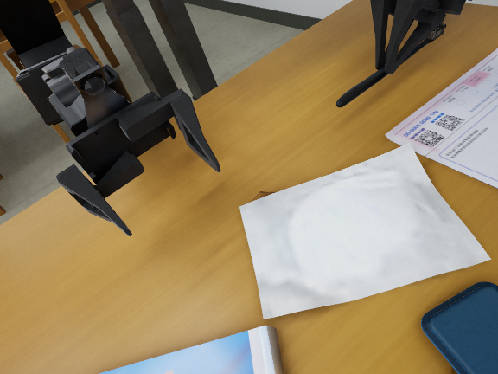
- From this vantage point, how far off is the white packet located at (341,241)? Reply in plain English.
- 348 millimeters, roughly.
- What is the width of the white packet located at (341,241)? Reply in plain English.
- Approximately 187 millimeters.
